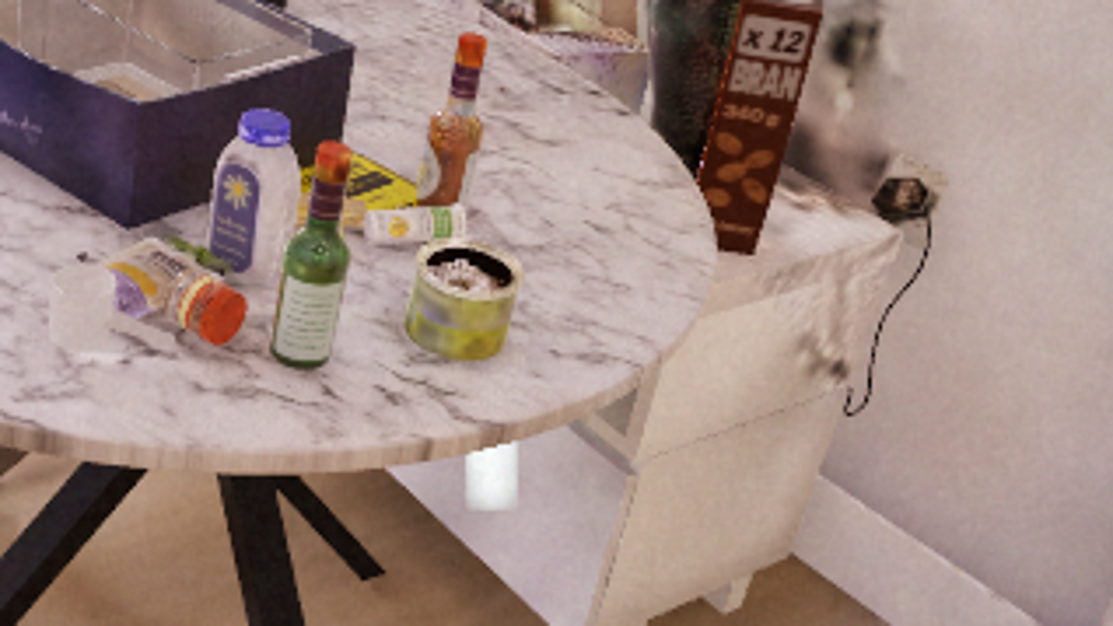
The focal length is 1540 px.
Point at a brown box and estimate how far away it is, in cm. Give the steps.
Pixel: (740, 176)
Endpoints: (717, 102), (794, 121)
Apparent span = sqrt((794 - 717)**2 + (121 - 102)**2) = 79 px
True span ~ 8.8 cm
Depth = focal length * true span / apparent span = 1540 * 8.8 / 79 = 171.5 cm
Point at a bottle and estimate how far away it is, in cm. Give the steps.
Pixel: (253, 257)
Endpoints: (210, 205), (296, 216)
Apparent span = sqrt((296 - 210)**2 + (216 - 205)**2) = 87 px
True span ~ 7.0 cm
Depth = focal length * true span / apparent span = 1540 * 7.0 / 87 = 123.9 cm
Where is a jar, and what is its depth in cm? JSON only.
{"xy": [194, 288], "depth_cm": 114.7}
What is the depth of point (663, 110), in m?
1.867
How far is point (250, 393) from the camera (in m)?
1.109
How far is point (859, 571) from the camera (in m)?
2.182
